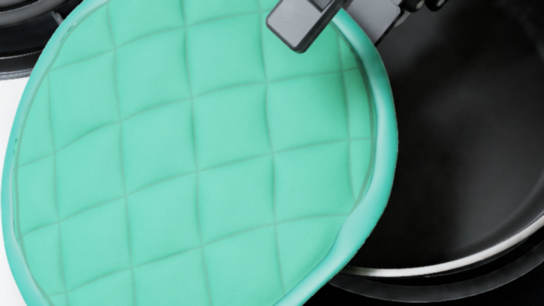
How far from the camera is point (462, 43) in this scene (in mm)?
695

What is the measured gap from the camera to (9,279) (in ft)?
2.174

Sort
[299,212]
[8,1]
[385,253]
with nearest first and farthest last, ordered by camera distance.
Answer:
[299,212]
[385,253]
[8,1]

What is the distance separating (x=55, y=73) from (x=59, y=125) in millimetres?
27

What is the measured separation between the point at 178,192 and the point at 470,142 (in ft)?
0.474

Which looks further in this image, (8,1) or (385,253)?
(8,1)

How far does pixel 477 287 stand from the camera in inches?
25.03

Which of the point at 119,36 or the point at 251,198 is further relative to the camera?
the point at 119,36

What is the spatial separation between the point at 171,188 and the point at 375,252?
98 mm

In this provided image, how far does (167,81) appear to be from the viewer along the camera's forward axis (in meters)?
0.639

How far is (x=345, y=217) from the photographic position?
1.968ft

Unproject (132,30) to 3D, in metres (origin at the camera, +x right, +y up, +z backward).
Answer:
(-0.064, 0.057, -0.653)

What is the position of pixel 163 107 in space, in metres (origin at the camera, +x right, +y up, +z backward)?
(-0.049, 0.021, -0.637)

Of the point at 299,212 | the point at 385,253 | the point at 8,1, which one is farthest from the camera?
the point at 8,1

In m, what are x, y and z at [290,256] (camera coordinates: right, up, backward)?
(0.008, -0.044, -0.596)

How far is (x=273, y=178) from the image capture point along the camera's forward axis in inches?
24.07

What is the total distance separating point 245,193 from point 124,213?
0.060 m

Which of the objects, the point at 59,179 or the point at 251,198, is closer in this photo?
the point at 251,198

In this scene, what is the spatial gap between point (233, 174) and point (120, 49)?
0.289ft

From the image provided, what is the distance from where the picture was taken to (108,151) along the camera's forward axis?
0.643 meters

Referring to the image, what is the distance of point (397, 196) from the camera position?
657 millimetres

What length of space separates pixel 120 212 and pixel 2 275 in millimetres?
73

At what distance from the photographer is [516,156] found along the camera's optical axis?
663 mm
